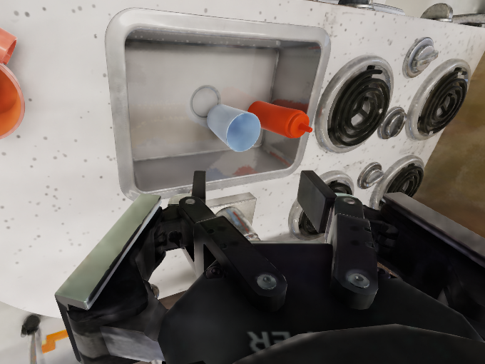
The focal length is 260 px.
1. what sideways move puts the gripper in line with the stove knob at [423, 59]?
26.9 centimeters to the right
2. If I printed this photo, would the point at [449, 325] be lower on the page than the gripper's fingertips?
yes
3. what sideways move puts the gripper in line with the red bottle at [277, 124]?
6.0 centimeters to the right
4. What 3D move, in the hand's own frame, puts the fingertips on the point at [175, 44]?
6.4 centimeters to the left, 8.1 centimeters up and 18.6 centimeters forward
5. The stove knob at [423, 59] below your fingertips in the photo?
no
